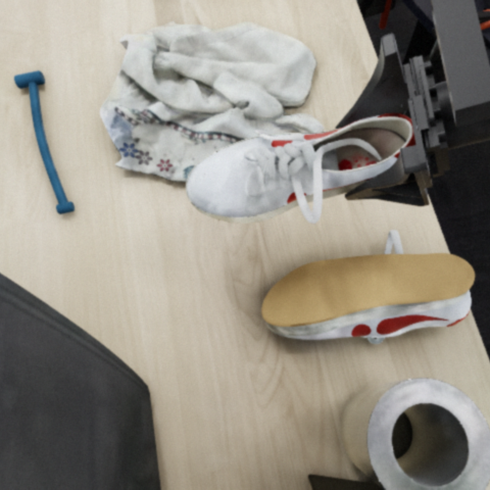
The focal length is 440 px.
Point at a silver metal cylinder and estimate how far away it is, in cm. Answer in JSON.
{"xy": [442, 421], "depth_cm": 39.0}
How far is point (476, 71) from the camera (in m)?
0.279
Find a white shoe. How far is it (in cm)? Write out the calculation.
Location: (363, 284)
Opposite edges: (262, 316), (471, 265)
Size in the image = √((471 - 262)² + (316 - 265)²) = 215 px
True size ≈ 23.7 cm
Distance from the camera = focal length · true size / size in the image = 440 · 23.7 / 215 = 48.5 cm
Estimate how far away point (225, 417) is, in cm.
49.9
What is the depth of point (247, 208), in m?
0.438
